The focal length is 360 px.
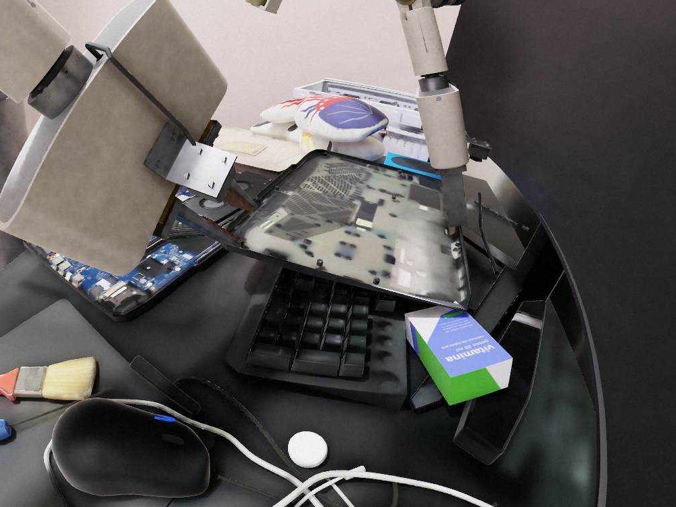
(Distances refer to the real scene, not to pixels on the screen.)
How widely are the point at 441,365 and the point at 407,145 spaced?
0.729 meters

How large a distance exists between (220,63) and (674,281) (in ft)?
6.148

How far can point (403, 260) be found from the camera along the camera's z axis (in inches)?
14.96

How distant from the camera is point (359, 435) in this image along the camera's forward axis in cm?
25.1

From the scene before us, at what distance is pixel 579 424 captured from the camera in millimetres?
267

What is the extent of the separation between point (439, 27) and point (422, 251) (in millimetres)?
1354

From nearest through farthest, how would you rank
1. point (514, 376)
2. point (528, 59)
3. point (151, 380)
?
point (151, 380)
point (514, 376)
point (528, 59)

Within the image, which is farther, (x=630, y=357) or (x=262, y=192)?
(x=262, y=192)

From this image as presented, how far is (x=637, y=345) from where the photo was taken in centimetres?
12.7

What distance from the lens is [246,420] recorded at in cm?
24.7

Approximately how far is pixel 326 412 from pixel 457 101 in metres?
0.323

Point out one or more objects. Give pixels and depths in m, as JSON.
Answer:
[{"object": "white cable", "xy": [247, 452], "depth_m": 0.217}, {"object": "small box", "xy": [470, 361], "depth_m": 0.257}, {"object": "glossy black bar", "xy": [501, 412], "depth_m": 0.250}, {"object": "black mouse", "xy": [151, 444], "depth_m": 0.177}, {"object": "black laptop", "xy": [347, 243], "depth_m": 0.387}, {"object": "paint brush", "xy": [46, 380], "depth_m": 0.214}]

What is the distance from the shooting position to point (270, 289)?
363mm

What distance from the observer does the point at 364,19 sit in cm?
133.6

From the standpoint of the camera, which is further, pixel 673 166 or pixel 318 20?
pixel 318 20

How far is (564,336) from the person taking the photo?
37.5 centimetres

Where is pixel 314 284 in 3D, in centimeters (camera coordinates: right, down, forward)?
(-2.5, 3.3, 37.2)

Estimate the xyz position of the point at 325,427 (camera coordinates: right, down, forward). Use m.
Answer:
(-0.010, 0.133, 0.253)
